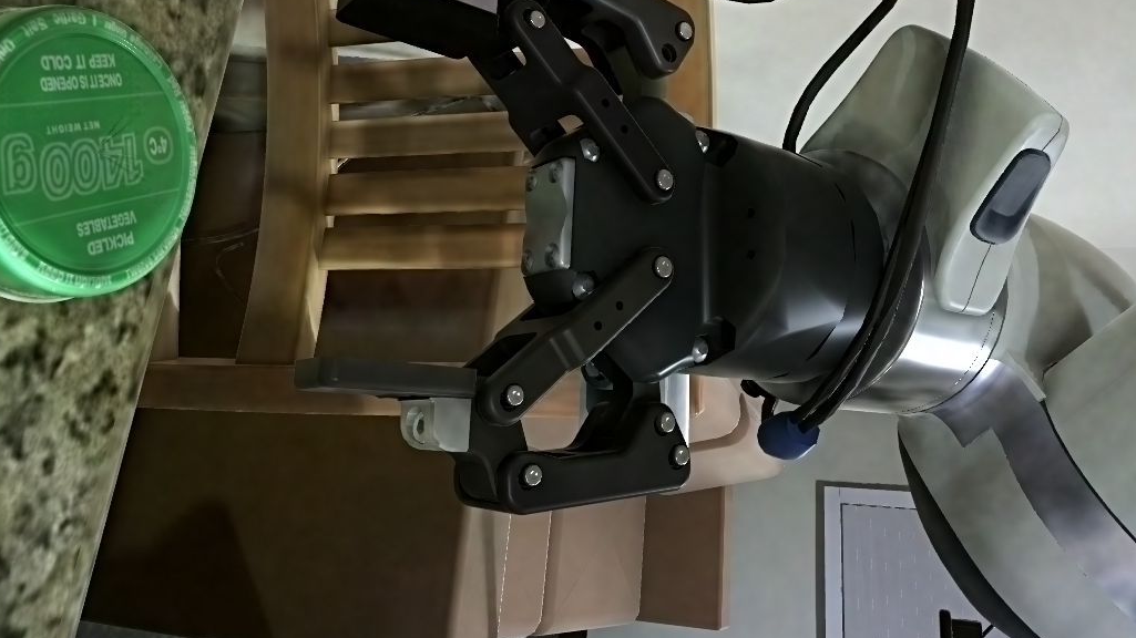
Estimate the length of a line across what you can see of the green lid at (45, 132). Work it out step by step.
True size ~ 6.9 cm
Edges: (45, 5), (45, 302)
Size in the image = 302 - 5 = 297 px
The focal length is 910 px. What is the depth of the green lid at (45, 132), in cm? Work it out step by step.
Depth = focal length * true size / size in the image = 910 * 6.9 / 297 = 21.1 cm
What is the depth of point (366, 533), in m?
1.074
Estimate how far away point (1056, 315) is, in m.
0.319
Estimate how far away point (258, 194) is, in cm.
131.9
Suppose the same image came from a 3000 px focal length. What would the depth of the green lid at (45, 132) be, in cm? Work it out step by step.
Depth = focal length * true size / size in the image = 3000 * 6.9 / 297 = 69.7 cm
